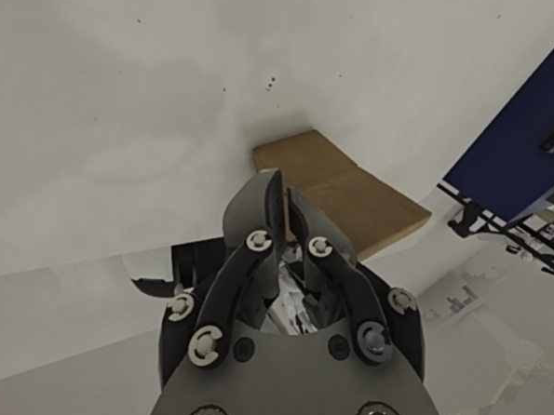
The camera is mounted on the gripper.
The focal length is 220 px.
Give me the side offset to point <347, 10>, measured from the fingertips. In centimeters, please. Digits only. Positive means right.
5.4
